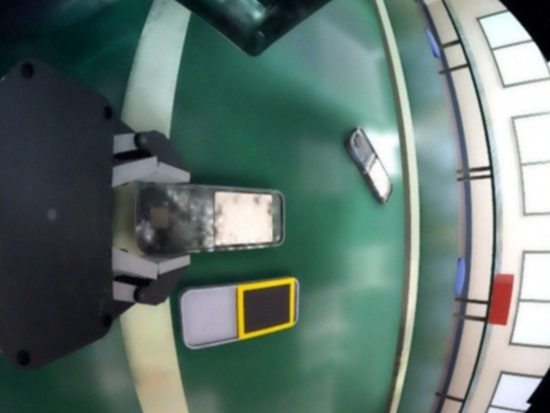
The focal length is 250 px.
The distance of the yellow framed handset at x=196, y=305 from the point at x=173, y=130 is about 13.7 centimeters.
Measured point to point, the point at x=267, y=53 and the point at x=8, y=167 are 26.5 centimeters apart.
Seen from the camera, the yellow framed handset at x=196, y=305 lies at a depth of 18.0 centimeters.
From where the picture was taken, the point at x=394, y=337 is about 38.1 centimeters away.
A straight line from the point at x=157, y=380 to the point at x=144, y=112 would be 21.1 centimeters long.
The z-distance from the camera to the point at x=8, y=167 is 3.5 centimeters.
